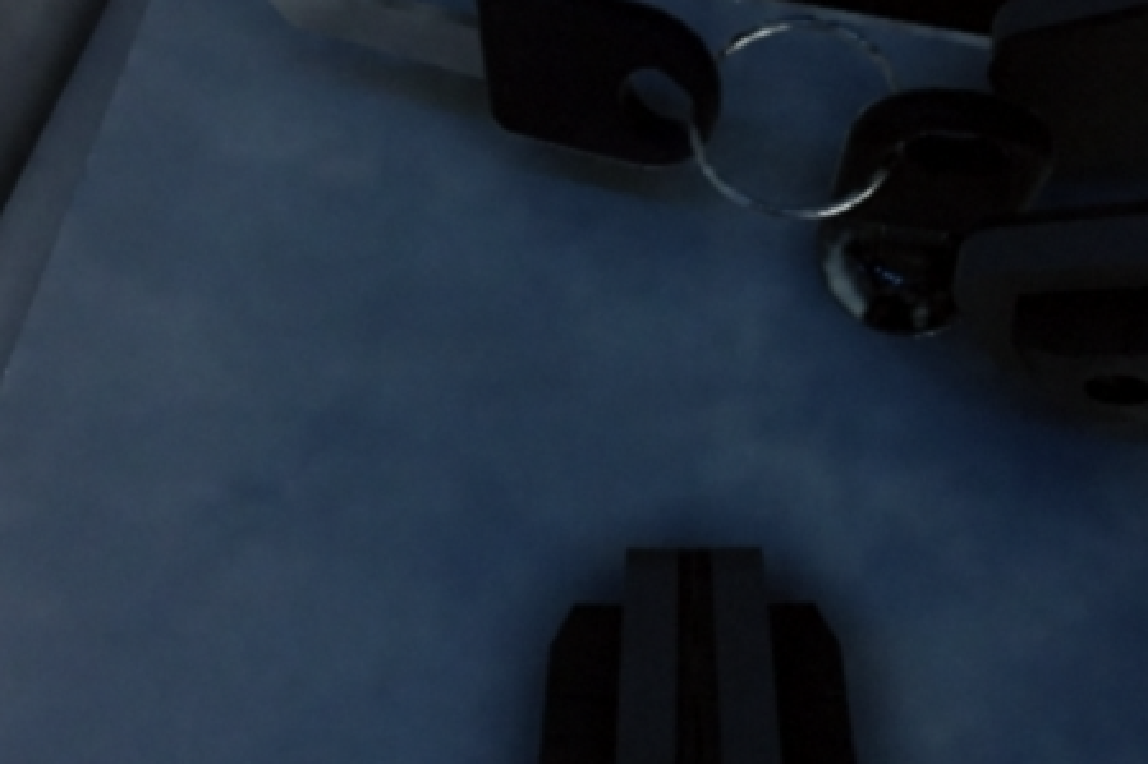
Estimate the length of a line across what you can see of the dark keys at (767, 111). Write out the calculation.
Actual size ≈ 8.2 cm
Edge pixels: (276, 8), (1051, 171)
Size in pixels = sqrt((1051 - 276)^2 + (171 - 8)^2) = 792 px
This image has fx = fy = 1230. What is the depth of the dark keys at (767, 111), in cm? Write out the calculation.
Depth = focal length * actual size / size in pixels = 1230 * 8.2 / 792 = 12.7 cm
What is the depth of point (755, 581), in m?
0.12
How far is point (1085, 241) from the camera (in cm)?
11.2
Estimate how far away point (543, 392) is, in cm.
14.7
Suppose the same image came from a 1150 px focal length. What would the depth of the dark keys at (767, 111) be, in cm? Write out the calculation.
Depth = focal length * actual size / size in pixels = 1150 * 8.2 / 792 = 11.9 cm
